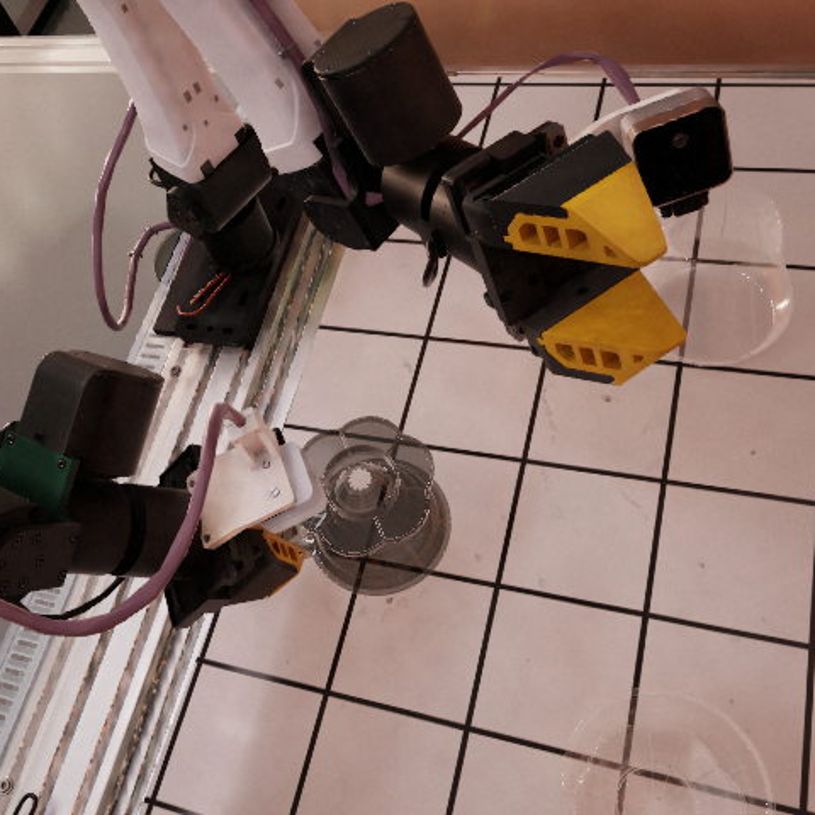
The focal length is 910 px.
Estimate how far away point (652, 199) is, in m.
0.435
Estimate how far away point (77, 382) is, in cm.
48.1
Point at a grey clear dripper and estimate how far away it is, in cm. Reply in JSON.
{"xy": [350, 540], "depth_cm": 59.1}
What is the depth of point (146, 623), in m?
0.710
